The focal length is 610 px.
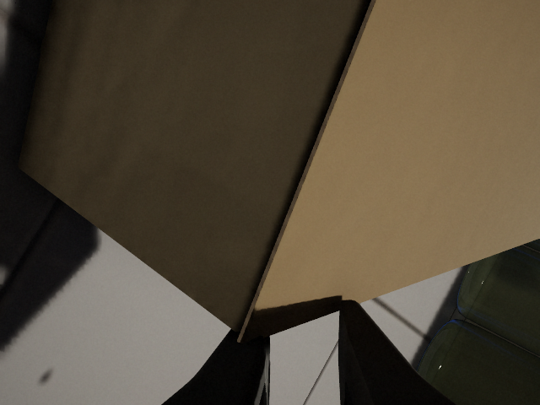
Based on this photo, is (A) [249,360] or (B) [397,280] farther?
(B) [397,280]

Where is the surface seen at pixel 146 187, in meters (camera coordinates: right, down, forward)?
(-0.021, -0.002, 0.103)

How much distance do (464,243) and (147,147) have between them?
9.8 cm

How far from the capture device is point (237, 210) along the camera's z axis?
9.2 centimetres

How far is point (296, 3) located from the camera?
0.09 m

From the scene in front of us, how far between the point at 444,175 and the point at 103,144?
6.8cm

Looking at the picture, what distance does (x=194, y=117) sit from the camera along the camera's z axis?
0.315ft

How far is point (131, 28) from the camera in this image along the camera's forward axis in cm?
10.4

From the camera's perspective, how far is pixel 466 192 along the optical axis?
144mm

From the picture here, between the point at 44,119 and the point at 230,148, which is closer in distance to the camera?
the point at 230,148

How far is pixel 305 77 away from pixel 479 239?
0.11 m

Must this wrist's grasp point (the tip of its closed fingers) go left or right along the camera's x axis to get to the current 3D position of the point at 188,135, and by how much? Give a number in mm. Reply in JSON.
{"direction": "left", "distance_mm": 19}

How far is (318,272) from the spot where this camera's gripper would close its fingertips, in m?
0.02

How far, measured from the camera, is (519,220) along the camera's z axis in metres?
0.21

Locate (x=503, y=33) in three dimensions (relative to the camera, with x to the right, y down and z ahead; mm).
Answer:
(44, -32, 115)

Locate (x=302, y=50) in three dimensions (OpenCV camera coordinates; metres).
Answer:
(0.004, -0.021, 0.084)

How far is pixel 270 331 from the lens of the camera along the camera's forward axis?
9.6 centimetres

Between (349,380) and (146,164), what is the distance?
0.158 ft

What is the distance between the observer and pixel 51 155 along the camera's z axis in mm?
117

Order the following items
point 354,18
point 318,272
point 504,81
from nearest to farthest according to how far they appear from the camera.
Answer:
point 354,18, point 318,272, point 504,81

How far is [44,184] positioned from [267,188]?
53mm

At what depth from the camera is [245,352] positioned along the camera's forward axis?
3.45 inches

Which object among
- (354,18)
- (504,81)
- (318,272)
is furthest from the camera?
(504,81)

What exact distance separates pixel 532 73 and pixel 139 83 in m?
0.09

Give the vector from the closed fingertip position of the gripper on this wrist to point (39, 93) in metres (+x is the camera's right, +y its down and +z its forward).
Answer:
(-0.051, -0.045, 0.003)

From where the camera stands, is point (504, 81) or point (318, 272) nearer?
point (318, 272)

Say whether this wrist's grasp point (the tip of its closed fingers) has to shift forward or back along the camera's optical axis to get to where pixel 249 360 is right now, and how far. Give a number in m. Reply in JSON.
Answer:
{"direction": "back", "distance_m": 0.031}
